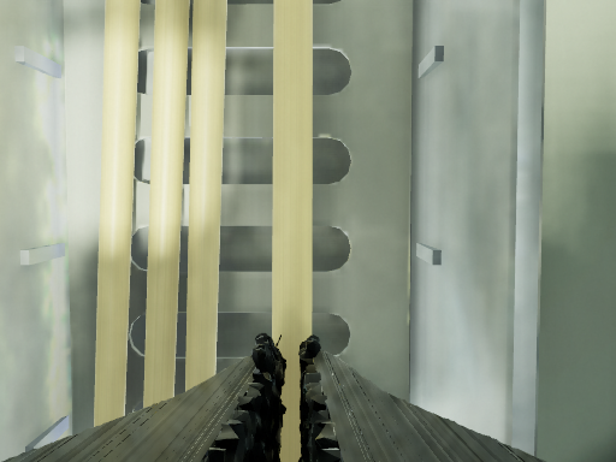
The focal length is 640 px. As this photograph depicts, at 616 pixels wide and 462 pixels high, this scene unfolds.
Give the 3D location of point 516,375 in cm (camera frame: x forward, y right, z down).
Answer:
(9.0, 2.9, 2.0)

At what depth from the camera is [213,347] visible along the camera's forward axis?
13.9 centimetres

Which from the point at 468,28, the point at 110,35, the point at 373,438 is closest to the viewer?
the point at 373,438

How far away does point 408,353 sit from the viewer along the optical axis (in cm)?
14.4

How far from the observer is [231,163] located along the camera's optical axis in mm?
147

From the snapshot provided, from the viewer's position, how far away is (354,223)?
14.2 cm

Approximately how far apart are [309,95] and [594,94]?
75mm

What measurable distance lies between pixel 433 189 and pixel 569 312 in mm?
47

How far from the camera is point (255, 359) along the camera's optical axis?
81 millimetres

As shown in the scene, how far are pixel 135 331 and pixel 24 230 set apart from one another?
35 mm

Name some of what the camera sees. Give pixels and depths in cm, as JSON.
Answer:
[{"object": "chopstick", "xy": [116, 345], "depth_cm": 13.8}]

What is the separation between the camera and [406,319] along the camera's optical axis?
0.471ft

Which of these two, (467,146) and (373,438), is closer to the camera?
(373,438)

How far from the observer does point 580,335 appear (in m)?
0.150

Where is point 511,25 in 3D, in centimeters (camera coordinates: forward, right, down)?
(8.8, 2.8, -2.8)

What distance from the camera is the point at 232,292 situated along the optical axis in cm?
14.3

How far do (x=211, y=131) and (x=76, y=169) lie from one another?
0.107ft

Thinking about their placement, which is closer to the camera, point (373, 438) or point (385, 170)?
point (373, 438)
